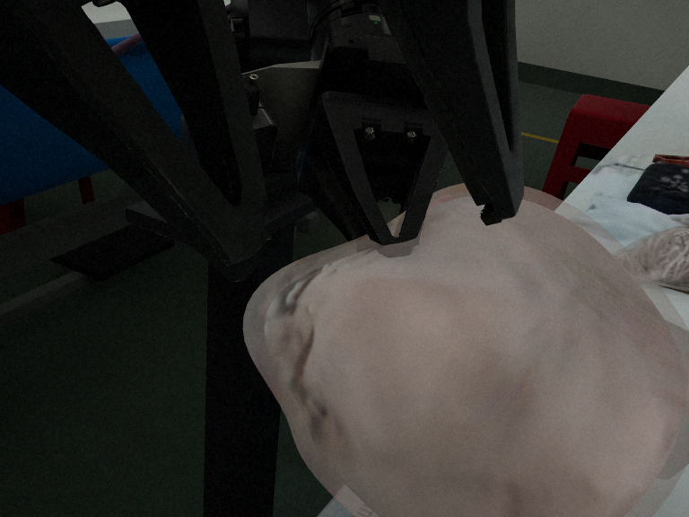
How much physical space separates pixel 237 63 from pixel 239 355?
0.562 metres

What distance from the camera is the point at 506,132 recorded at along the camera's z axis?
125 millimetres

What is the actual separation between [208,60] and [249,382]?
58.0 centimetres

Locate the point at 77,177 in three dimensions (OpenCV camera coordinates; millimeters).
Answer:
(-486, -148, 1340)

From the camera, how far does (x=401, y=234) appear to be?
0.333 meters

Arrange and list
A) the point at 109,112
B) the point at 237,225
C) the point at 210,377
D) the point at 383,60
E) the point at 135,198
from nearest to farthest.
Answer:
the point at 109,112 < the point at 237,225 < the point at 383,60 < the point at 210,377 < the point at 135,198

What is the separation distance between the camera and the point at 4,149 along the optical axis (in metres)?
1.149

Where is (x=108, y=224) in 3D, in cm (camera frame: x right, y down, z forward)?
(-58.3, -8.3, 181.6)

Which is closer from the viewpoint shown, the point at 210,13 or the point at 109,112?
the point at 109,112

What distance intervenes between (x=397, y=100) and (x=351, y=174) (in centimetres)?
4.8

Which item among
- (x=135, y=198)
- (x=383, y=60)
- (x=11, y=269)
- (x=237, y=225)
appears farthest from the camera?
(x=135, y=198)

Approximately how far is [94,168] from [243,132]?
4.244 ft

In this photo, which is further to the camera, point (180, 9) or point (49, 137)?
point (49, 137)

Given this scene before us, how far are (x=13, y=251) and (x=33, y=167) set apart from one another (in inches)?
17.27

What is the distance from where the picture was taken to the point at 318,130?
0.354m

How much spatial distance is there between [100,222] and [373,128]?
1.565 metres

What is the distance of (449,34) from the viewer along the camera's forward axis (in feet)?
0.333

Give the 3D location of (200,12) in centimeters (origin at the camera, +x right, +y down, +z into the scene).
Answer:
(-3.0, -5.1, 15.3)

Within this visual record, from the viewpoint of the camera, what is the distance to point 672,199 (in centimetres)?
73.3

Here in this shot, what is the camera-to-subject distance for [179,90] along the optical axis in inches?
6.14

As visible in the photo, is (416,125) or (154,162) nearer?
(154,162)

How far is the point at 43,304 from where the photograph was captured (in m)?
1.798

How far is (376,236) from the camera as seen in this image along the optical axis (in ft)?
1.085
